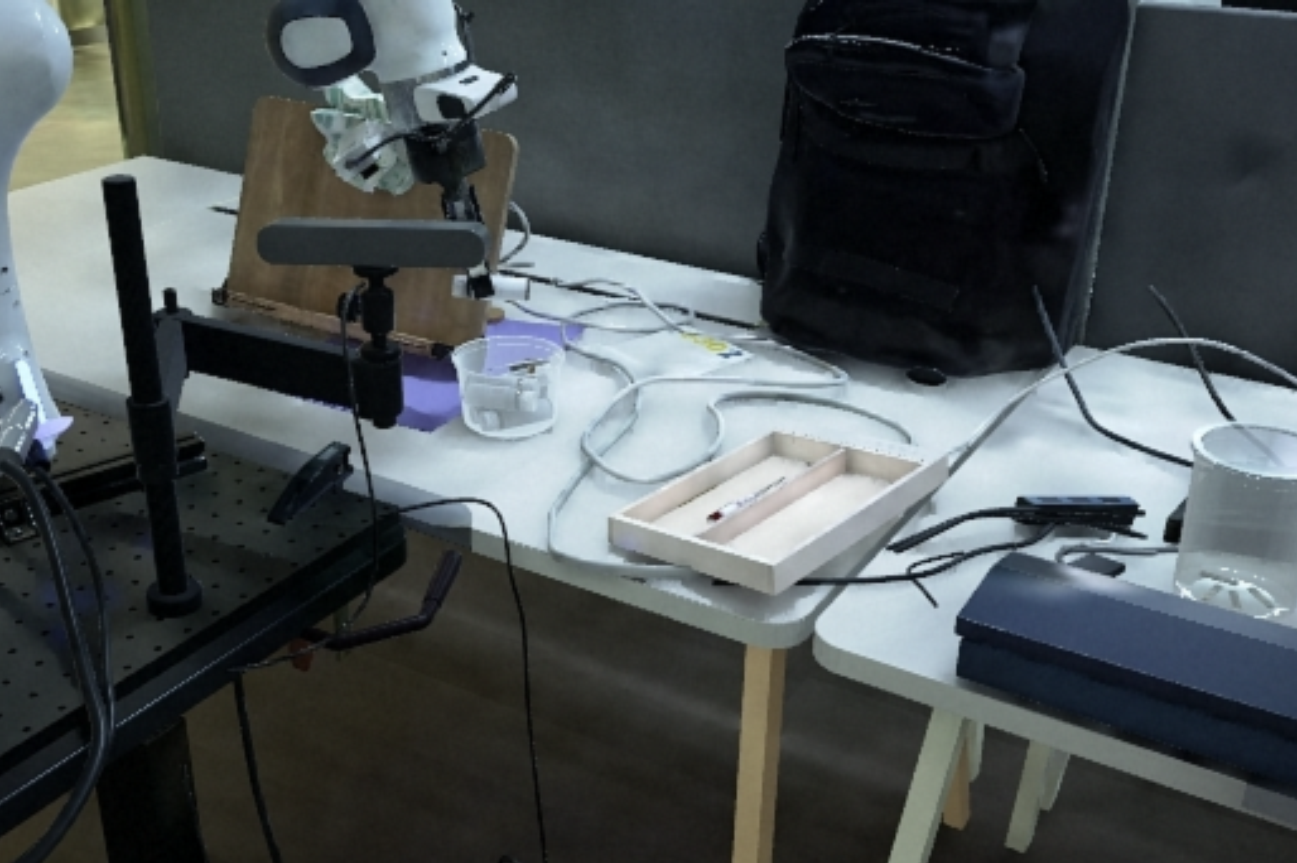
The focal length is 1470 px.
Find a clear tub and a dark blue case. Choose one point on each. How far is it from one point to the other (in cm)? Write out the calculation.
Clear tub: at (488, 407), depth ≈ 149.9 cm
Dark blue case: at (1265, 667), depth ≈ 105.3 cm
Difference in the image plane ≈ 61.9 cm
Depth difference = 149.9 - 105.3 = 44.6 cm
Total distance = √(difference in the image plane² + depth difference²) = √(61.9² + 44.6²) = 76.3 cm
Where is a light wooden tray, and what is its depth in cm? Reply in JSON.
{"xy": [826, 493], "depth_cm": 138.0}
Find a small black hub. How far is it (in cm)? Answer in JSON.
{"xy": [1091, 503], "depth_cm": 132.4}
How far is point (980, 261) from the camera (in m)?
1.627
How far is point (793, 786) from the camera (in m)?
2.141
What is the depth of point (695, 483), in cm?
138.9
